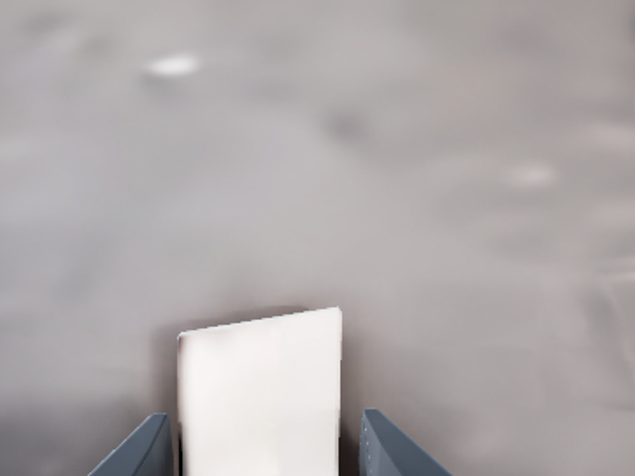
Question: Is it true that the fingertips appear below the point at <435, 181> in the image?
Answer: Yep

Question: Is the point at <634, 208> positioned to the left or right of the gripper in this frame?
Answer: Right

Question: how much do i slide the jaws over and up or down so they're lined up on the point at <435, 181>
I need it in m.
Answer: Right: 0.041 metres / up: 0.034 metres

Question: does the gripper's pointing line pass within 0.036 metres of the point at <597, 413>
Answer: Nope

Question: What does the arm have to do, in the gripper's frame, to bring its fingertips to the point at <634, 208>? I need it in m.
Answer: Right: 0.086 metres / up: 0.030 metres / forward: 0.042 metres

